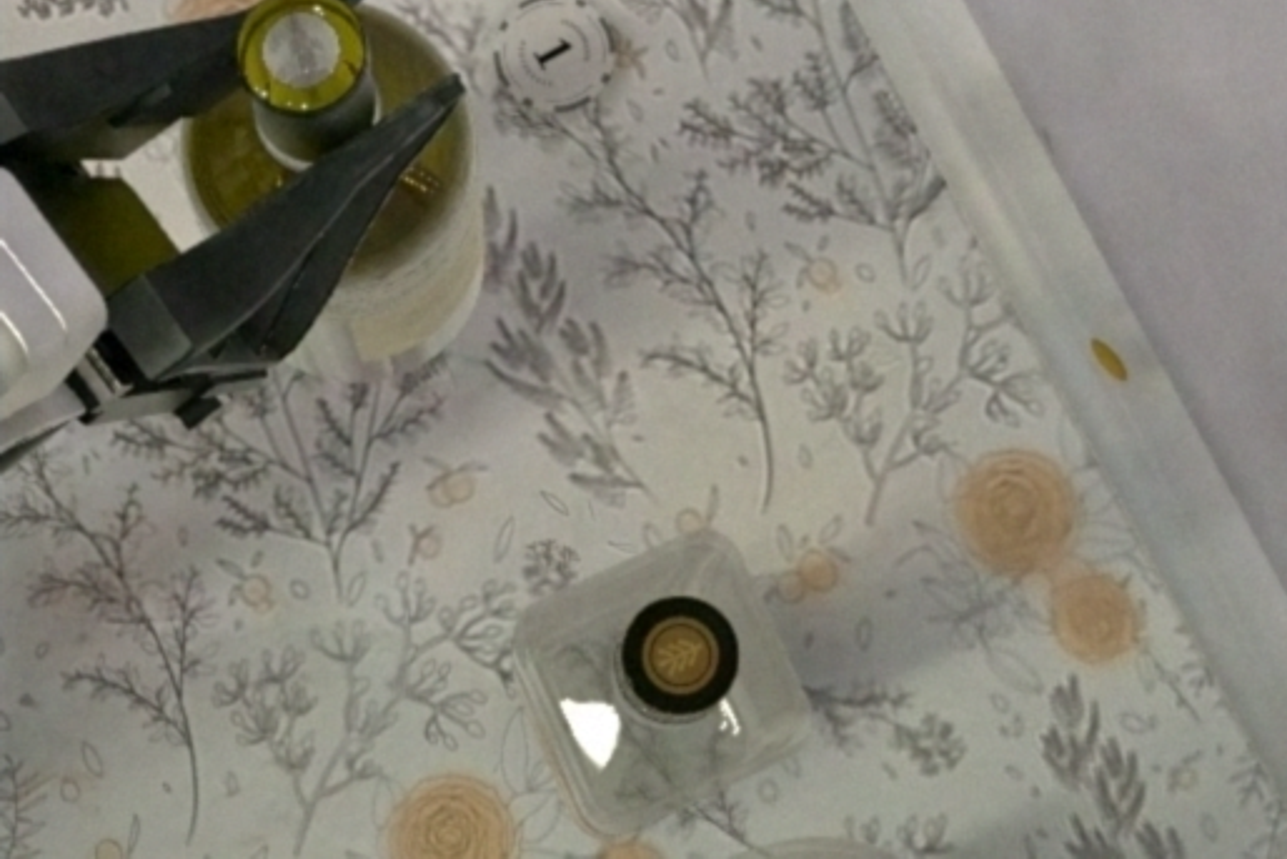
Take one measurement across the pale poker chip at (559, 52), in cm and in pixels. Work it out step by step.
Physical size ~ 3.9 cm
Endpoints: (493, 52), (615, 52)
Size in the image = 615 - 493 = 122 px
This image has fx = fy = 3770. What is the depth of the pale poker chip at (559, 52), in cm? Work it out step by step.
Distance = focal length * physical size / size in the image = 3770 * 3.9 / 122 = 120.5 cm
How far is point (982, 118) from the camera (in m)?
1.229
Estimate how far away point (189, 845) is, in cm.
114.4
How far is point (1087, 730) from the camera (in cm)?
117.6
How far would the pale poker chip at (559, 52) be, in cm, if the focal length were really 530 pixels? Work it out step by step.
Distance = focal length * physical size / size in the image = 530 * 3.9 / 122 = 16.9 cm
